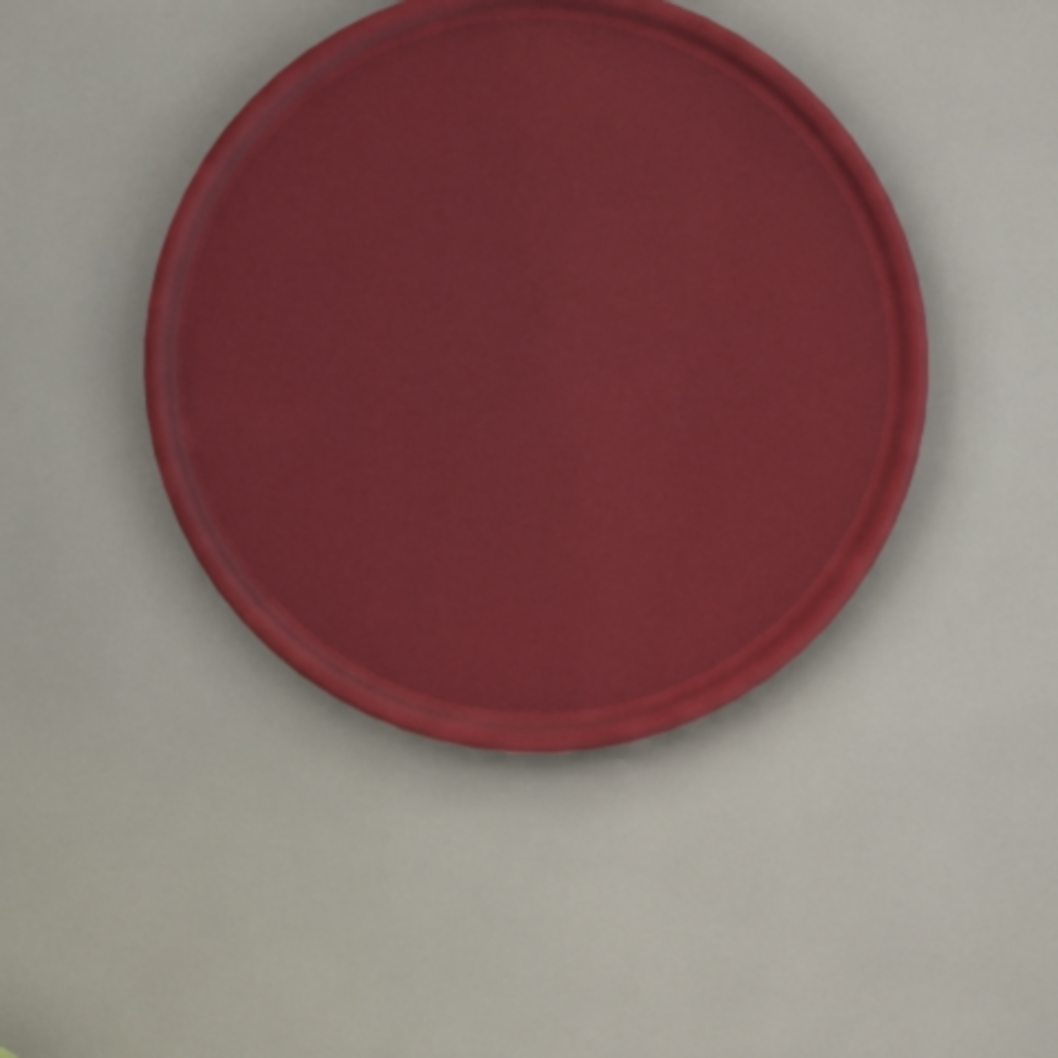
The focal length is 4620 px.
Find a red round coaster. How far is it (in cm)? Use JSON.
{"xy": [450, 234], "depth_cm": 53.0}
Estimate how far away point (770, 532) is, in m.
0.53
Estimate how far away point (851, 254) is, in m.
0.53
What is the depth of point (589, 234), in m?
0.53
